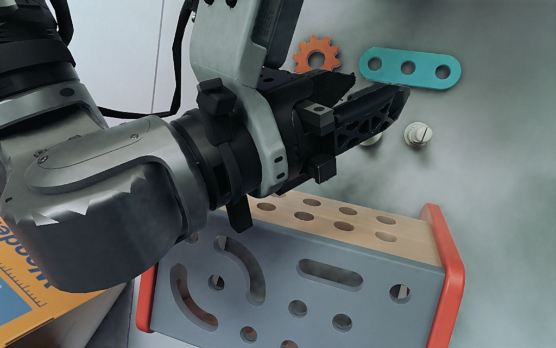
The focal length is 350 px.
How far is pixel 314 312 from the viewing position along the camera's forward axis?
10.57 inches

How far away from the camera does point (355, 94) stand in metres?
0.189

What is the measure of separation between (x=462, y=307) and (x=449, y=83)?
24.6 centimetres

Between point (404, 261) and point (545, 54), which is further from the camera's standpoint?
point (545, 54)

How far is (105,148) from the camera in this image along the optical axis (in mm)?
136

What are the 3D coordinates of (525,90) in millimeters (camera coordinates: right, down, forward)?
(251, -84, 352)

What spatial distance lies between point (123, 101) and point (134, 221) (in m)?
0.391

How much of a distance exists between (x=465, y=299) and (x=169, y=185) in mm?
371

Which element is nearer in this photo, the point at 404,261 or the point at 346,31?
the point at 404,261

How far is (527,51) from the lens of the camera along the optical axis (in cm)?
34.9

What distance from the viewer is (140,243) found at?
140 mm

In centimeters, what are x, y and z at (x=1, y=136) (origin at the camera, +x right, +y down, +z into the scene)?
(-12.4, -1.7, 15.7)

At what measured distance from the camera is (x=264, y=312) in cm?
27.9

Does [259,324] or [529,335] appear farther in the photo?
[529,335]

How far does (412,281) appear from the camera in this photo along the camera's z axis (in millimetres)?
247

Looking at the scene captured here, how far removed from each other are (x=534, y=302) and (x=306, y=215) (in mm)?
272

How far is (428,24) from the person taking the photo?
36.9 cm
